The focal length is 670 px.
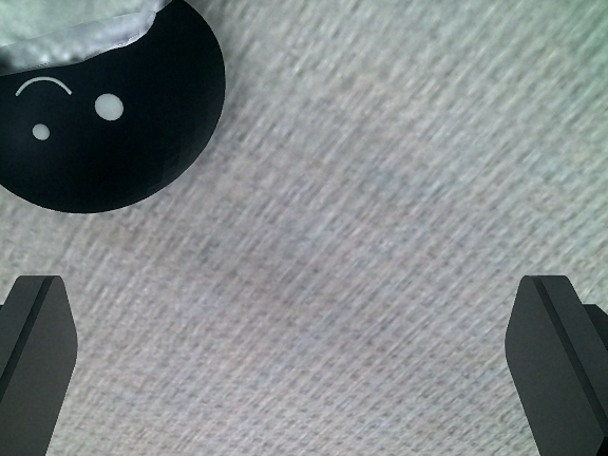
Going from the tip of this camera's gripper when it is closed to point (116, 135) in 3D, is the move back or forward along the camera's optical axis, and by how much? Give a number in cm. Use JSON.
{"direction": "forward", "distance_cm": 5.5}

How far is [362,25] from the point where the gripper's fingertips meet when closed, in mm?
142

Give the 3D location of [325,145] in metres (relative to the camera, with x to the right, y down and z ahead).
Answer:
(0.009, -0.033, 0.270)

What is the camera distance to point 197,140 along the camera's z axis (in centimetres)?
20.7

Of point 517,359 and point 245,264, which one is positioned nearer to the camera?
point 517,359

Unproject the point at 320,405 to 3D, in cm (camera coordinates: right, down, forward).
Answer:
(0.9, 9.4, 35.4)

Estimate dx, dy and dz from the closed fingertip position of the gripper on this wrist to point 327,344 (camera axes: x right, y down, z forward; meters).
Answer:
(0.014, 0.045, 0.197)

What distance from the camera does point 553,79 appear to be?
257mm

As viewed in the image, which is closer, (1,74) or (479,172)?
(1,74)

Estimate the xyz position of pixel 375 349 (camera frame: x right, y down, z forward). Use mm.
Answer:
(35, 60, 333)

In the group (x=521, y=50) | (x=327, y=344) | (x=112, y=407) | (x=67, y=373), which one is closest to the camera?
(x=67, y=373)

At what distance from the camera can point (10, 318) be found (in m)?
0.109

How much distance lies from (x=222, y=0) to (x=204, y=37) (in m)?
0.047

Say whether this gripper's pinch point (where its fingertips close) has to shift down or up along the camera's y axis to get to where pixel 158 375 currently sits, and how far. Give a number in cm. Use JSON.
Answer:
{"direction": "down", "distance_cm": 6.3}

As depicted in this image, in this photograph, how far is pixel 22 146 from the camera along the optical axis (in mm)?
189

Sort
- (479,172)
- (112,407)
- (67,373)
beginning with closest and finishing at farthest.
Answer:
(67,373), (479,172), (112,407)

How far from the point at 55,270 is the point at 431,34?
192 mm

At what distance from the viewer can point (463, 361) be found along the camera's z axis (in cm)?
33.9

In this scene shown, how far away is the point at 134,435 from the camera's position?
36.4 centimetres

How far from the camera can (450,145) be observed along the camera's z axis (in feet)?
0.892

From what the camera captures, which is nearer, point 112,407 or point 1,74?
point 1,74

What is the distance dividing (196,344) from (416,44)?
17.6cm

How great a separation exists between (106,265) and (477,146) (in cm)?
17.0

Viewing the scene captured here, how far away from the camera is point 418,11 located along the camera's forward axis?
0.793 feet

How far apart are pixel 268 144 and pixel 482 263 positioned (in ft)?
0.372

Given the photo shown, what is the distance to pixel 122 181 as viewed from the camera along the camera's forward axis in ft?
0.651

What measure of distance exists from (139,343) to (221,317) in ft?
0.145
